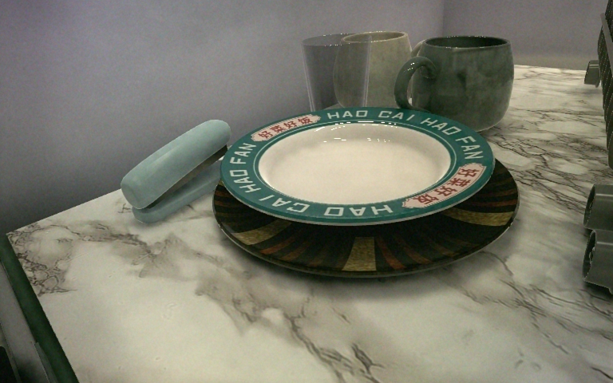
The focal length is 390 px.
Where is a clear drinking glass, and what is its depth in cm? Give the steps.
Position in the image: (339, 73)
Opposite edges: (304, 74), (369, 68)
Size in pixels = √((369 - 304)² + (74 - 68)²) = 65 px
Real size ≈ 6.7 cm
Distance = focal length × real size / size in pixels = 390 × 6.7 / 65 = 40.2 cm
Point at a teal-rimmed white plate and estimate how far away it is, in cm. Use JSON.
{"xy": [419, 156], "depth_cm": 32.8}
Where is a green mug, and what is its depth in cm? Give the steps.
Position in the image: (480, 101)
Opposite edges: (409, 59), (511, 92)
Size in pixels = √((511 - 409)² + (92 - 59)²) = 107 px
Real size ≈ 10.6 cm
Distance = focal length × real size / size in pixels = 390 × 10.6 / 107 = 38.6 cm
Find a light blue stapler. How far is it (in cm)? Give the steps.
Position in the image: (184, 175)
Opposite edges: (128, 202), (226, 145)
Size in pixels = √((226 - 128)² + (202 - 145)²) = 113 px
Real size ≈ 9.7 cm
Distance = focal length × real size / size in pixels = 390 × 9.7 / 113 = 33.5 cm
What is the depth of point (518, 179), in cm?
31.6
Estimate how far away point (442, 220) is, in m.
0.26
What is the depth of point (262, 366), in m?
0.18
